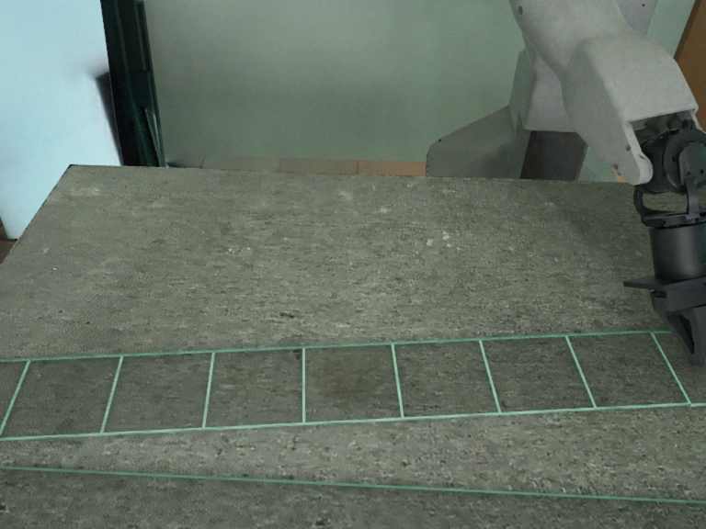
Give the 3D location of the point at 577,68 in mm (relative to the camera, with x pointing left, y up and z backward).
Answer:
(-254, 222, -686)

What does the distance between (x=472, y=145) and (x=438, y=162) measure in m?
0.094

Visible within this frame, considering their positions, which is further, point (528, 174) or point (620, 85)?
point (528, 174)

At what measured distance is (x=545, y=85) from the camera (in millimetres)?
1132

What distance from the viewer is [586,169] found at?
1.474 metres

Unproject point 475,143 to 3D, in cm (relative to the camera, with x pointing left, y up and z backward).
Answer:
(-31.2, 30.7, -153.9)

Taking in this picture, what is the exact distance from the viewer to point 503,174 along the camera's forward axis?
4.895 ft

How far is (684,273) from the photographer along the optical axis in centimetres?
62.4

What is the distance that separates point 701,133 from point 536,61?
545mm

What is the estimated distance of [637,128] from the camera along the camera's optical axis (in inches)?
26.86

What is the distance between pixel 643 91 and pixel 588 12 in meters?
0.124

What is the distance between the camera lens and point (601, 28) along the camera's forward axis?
0.682 metres

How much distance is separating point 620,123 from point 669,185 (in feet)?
0.267

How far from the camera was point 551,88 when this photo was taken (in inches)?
44.67

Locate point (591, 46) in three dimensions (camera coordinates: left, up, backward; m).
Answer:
(-0.263, 0.240, -0.667)

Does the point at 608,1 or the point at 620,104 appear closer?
the point at 620,104

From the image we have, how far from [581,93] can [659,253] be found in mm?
199

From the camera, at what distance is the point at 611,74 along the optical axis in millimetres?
641

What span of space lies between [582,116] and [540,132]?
1.790ft

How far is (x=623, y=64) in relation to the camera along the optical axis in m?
0.649

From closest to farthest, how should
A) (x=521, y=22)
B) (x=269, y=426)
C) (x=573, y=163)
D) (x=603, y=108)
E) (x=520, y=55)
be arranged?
(x=269, y=426)
(x=603, y=108)
(x=521, y=22)
(x=573, y=163)
(x=520, y=55)

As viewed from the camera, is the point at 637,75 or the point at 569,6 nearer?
the point at 637,75

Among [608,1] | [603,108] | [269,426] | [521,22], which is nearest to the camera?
[269,426]
